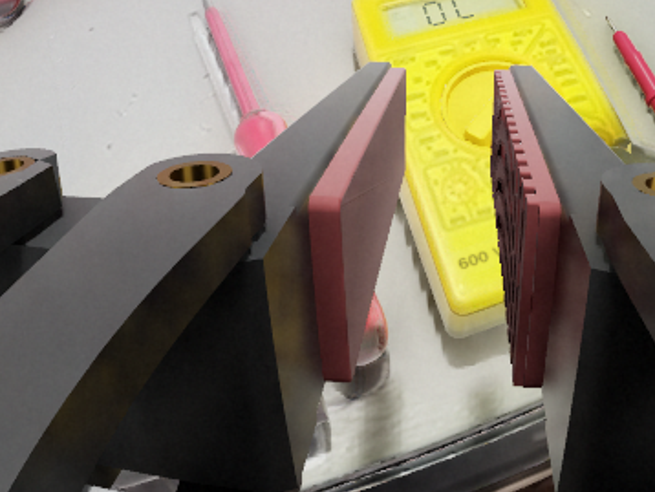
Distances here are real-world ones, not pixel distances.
The vector from the spot at <487, 472> to the spot at <156, 491> has a length of 10.5 cm.
The spot at <319, 478> has a depth from the camera of 17.7 cm.
The camera is separated from the spot at <483, 357> by 18.3 cm.
The spot at <156, 491> sits 18.2 cm from the camera.
Between the spot at <622, 185> and the spot at <487, 472>, the one that lies farther from the camera is the spot at <487, 472>.
